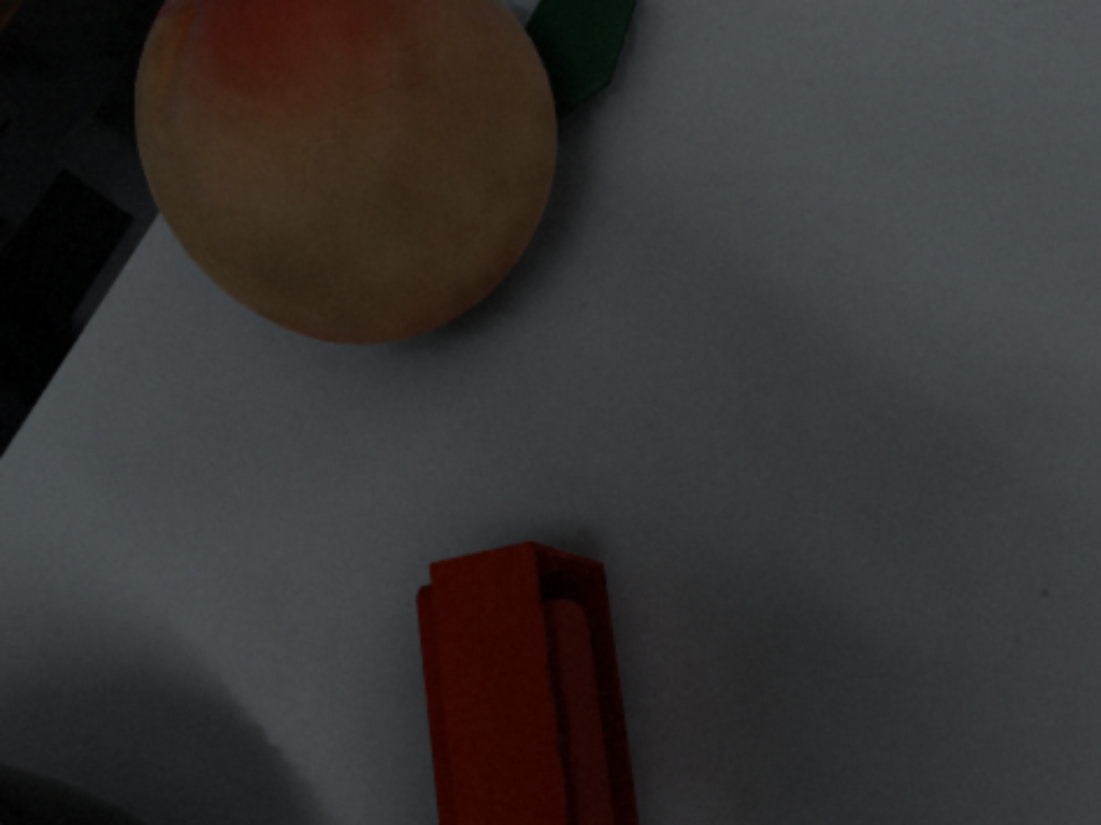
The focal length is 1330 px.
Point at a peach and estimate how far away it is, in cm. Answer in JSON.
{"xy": [305, 80], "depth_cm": 20.5}
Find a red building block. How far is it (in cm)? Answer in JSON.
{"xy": [516, 700], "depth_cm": 21.6}
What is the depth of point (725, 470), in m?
0.24
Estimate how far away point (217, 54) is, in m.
0.21
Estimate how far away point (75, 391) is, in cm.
30.6
